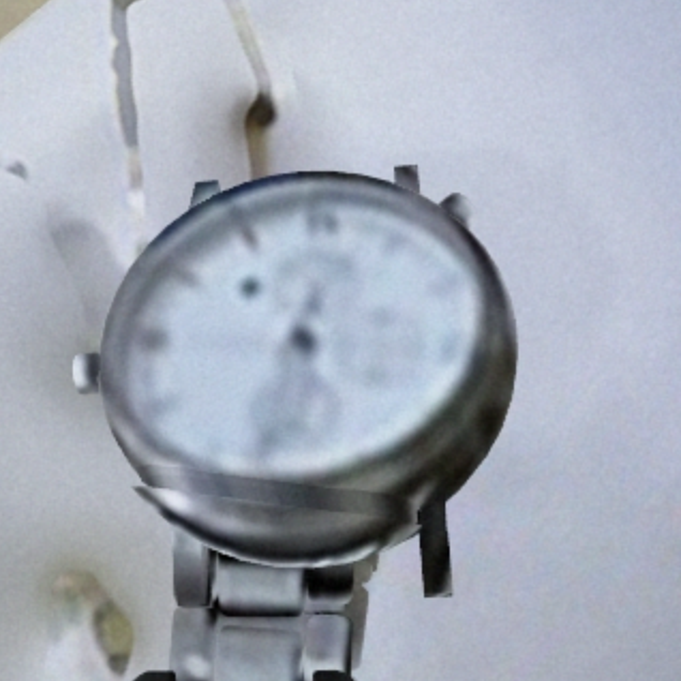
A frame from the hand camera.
The depth at the spot at (375, 487) is 95 millimetres.
The silver bracelet watch at (277, 491) lies at roughly 99 millimetres from the camera.
Looking through the camera, the spot at (457, 463) is about 97 millimetres away.
The range from the camera to the spot at (309, 356) is 103 millimetres.
